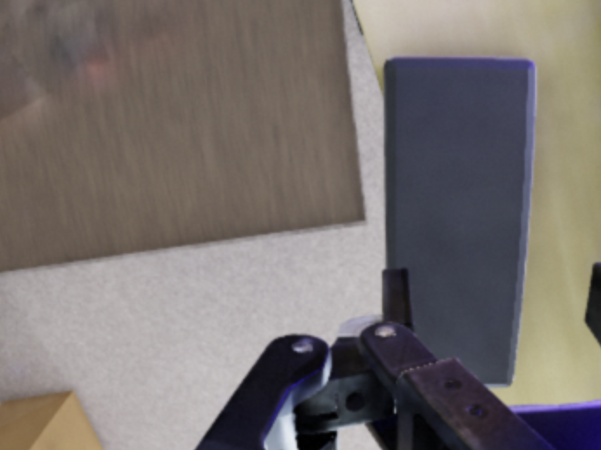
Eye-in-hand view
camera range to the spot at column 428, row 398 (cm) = 8.8
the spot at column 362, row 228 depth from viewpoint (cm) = 106.5
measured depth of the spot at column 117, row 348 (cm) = 124.7
